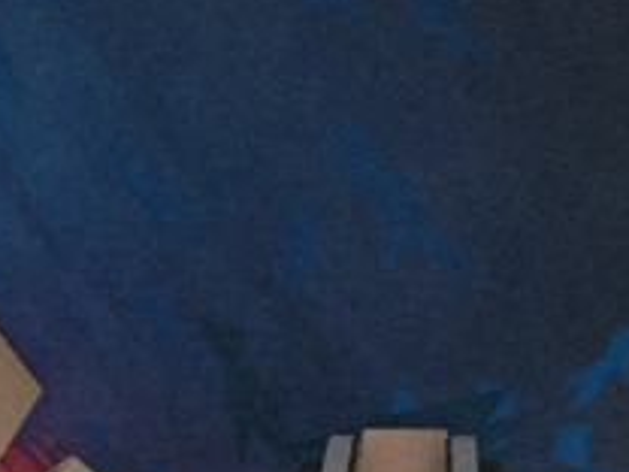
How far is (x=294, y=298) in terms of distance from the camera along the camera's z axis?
0.16m

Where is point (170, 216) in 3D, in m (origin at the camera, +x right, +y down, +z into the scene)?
(-0.036, -0.006, 0.157)

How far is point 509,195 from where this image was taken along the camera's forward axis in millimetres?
139

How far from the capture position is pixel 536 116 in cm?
13.0

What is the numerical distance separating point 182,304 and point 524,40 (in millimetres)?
106

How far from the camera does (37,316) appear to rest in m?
0.18

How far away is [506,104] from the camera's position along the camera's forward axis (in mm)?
130

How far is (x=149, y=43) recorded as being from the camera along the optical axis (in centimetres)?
13.8

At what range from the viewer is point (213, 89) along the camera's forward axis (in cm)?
14.0

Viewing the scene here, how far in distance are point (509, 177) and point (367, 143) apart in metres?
0.03

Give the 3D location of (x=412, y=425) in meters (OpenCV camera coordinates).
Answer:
(0.028, 0.054, 0.174)

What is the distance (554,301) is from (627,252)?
22 millimetres

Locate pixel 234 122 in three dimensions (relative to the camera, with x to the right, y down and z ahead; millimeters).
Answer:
(-18, -26, 143)

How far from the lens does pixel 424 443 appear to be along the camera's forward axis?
0.14m

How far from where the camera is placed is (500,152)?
13.5 centimetres

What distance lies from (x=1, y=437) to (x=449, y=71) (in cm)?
15.8
